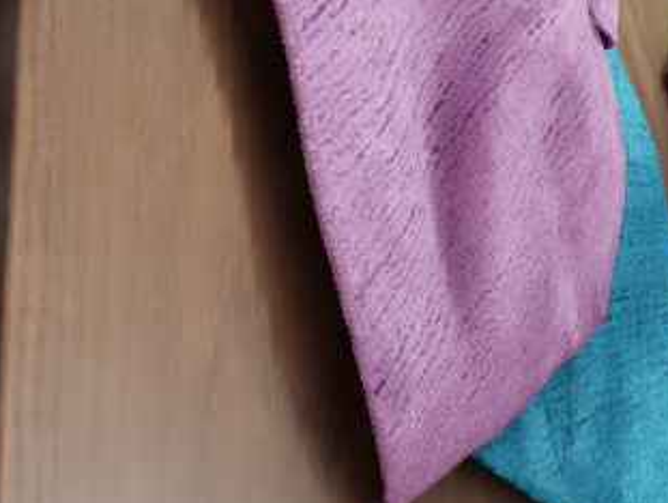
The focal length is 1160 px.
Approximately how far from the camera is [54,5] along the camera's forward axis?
280 millimetres

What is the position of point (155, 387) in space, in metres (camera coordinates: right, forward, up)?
(-0.039, 0.277, -0.030)

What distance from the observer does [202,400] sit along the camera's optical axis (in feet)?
0.94

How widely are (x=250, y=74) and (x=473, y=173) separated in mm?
74

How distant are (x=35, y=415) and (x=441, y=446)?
11.9 cm

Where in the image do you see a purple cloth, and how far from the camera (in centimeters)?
(456, 218), 34.6 centimeters

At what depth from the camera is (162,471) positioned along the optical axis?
0.898 ft

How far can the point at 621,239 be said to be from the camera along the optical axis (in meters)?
0.47

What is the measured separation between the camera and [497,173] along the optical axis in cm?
35.2

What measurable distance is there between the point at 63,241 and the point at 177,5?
7.8 cm

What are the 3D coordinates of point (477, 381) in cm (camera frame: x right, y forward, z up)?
(4.2, 33.9, -3.8)

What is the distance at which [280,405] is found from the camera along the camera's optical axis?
30.6 cm

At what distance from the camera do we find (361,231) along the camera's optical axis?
31.5 cm

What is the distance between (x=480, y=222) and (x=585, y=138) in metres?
0.07

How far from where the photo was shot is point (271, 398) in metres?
0.30
